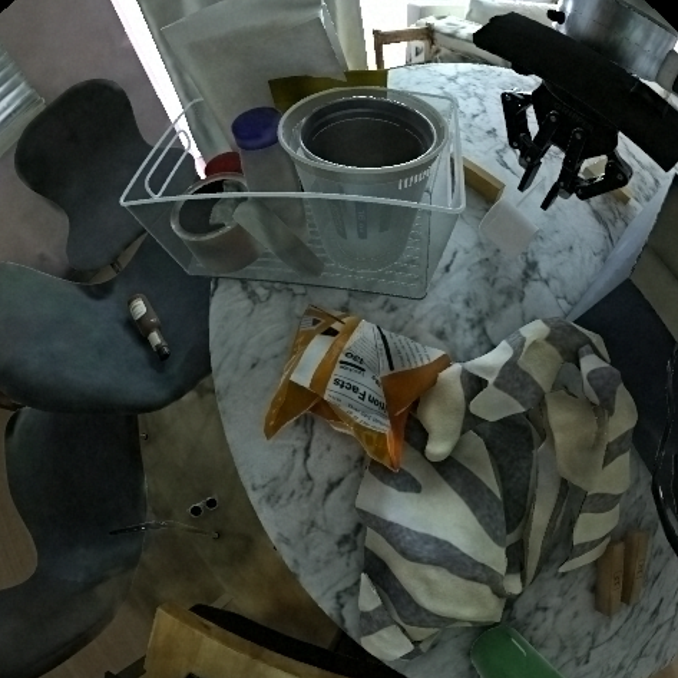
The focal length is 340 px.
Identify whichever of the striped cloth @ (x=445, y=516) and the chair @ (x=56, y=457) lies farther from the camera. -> The chair, by depth.
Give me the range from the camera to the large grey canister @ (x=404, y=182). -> It's about 19.6 cm away.
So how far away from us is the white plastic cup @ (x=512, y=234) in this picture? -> Estimated at 28.3 cm.
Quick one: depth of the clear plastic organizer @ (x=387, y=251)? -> Estimated at 24.0 cm.
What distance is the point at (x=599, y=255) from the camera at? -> 31.5 cm from the camera.
